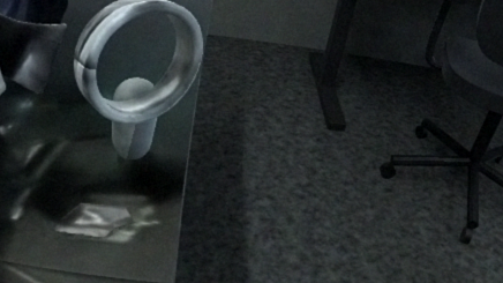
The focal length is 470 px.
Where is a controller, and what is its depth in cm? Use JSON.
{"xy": [125, 110], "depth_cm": 26.0}
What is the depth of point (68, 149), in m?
0.351
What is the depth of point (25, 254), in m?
0.259
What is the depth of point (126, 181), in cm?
33.7
